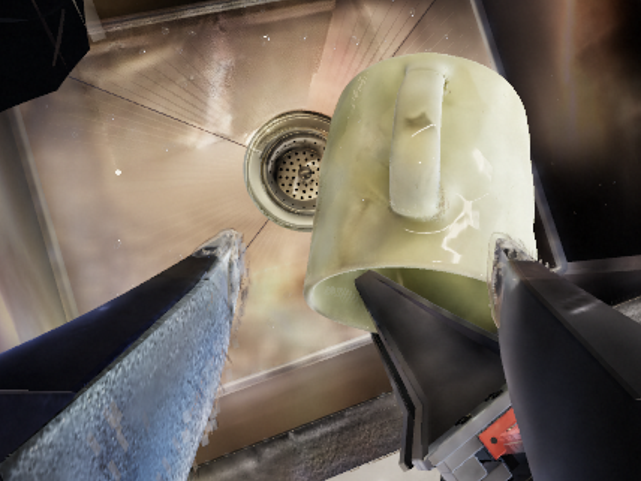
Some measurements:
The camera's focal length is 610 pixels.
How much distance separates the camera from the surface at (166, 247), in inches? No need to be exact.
Approx. 22 inches
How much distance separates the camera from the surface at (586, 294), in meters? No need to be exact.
Approx. 0.09 meters
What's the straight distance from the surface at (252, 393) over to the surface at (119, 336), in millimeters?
Approx. 432 millimeters
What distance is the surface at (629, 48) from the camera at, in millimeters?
Approx. 430 millimeters
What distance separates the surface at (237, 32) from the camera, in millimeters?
Approx. 574 millimeters
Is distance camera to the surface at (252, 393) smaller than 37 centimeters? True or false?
False
